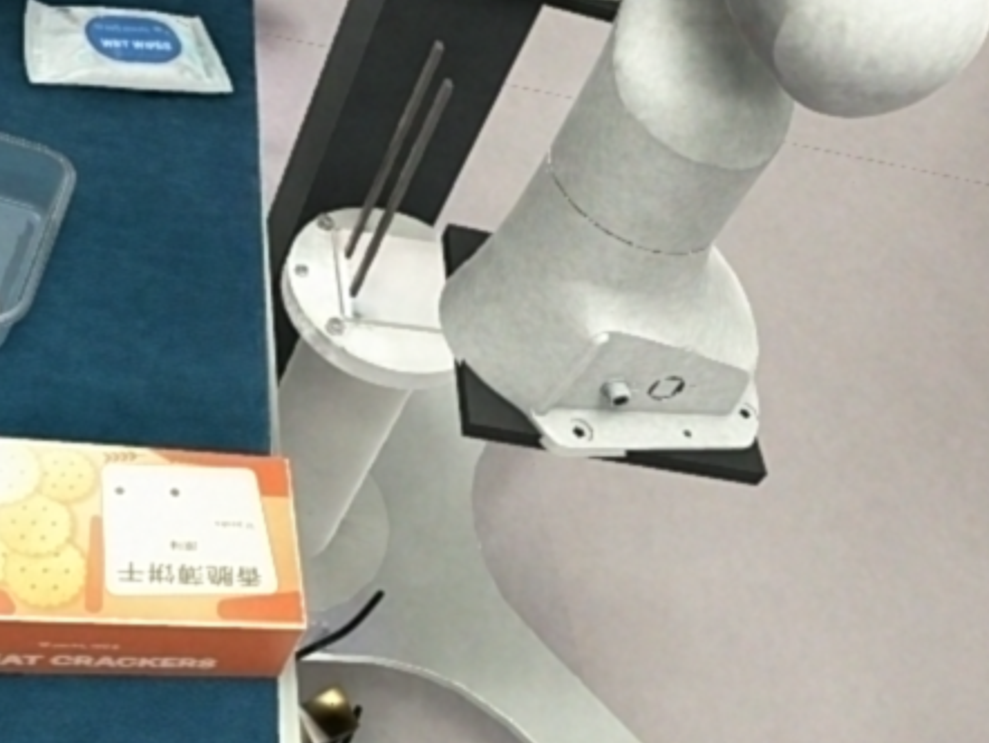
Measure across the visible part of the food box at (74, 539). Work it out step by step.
Actual size ≈ 10.4 cm
Edge pixels: (70, 673), (78, 443)
Size in pixels = √((78 - 70)² + (673 - 443)²) = 230 px
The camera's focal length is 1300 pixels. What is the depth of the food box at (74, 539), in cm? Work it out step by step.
Distance from the camera = focal length × actual size / size in pixels = 1300 × 10.4 / 230 = 58.8 cm
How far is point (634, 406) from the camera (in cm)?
80.7
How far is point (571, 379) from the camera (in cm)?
76.3
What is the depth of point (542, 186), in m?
0.748
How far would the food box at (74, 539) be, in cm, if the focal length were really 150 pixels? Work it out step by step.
Distance from the camera = focal length × actual size / size in pixels = 150 × 10.4 / 230 = 6.8 cm
